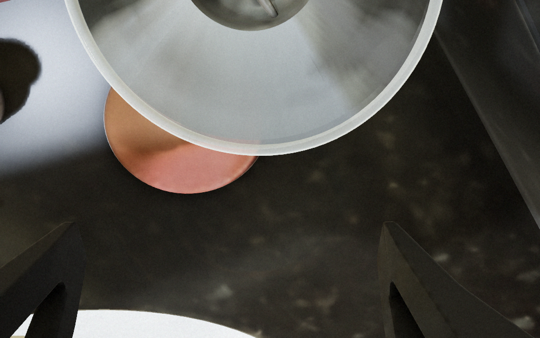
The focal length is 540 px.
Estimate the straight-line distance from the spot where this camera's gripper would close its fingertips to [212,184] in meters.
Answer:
0.061

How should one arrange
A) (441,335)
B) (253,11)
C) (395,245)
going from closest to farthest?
(441,335) → (395,245) → (253,11)

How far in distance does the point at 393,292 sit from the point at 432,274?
23mm

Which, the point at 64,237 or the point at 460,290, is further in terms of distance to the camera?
the point at 64,237

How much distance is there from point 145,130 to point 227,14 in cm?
4.8

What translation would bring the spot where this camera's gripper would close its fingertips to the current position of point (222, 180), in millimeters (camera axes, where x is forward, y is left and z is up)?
(59, 7, 14)

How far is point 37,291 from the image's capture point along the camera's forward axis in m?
0.113

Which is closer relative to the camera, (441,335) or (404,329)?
(441,335)

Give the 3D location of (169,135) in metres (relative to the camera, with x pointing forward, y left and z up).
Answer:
(0.188, 0.035, 0.012)

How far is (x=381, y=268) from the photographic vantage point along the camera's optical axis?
13.7cm

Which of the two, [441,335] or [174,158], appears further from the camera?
[174,158]

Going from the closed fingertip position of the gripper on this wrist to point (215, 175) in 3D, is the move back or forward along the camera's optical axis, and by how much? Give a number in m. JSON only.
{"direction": "forward", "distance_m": 0.057}

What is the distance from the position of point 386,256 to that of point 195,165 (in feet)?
0.285

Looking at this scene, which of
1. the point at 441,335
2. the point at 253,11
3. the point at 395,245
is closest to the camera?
the point at 441,335

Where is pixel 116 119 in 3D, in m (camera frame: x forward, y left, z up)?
(0.186, 0.053, 0.017)

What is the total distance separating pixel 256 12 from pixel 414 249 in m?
0.097

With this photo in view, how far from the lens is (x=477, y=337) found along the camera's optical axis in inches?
3.37

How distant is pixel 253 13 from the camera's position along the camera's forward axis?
0.177 metres

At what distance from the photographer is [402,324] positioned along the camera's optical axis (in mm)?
124

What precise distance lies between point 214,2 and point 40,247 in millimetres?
96

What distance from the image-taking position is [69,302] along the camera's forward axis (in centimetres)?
12.9

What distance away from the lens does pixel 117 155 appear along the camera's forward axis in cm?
19.2

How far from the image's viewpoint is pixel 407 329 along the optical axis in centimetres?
12.3

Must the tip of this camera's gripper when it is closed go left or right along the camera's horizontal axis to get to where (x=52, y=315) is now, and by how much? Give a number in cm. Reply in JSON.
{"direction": "left", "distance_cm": 4.0}

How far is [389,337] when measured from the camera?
12.7 centimetres

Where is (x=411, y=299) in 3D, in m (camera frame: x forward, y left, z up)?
(0.109, -0.029, -0.026)
